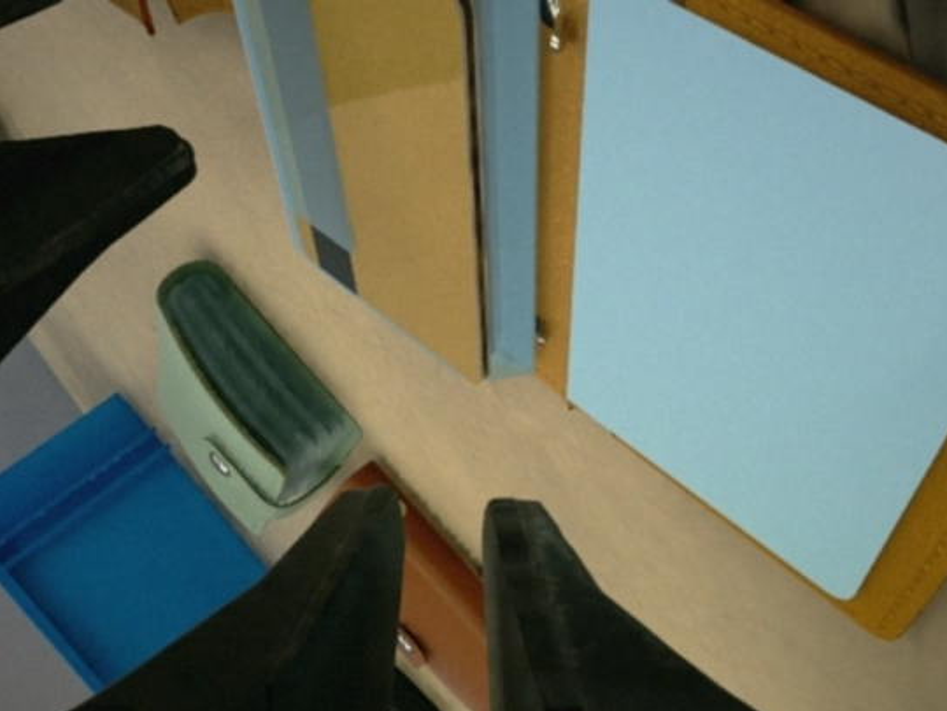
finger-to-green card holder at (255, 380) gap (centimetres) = 20.5
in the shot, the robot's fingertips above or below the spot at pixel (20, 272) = below
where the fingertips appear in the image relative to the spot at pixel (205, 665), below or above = above
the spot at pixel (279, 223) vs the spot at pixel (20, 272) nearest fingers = spot at pixel (20, 272)
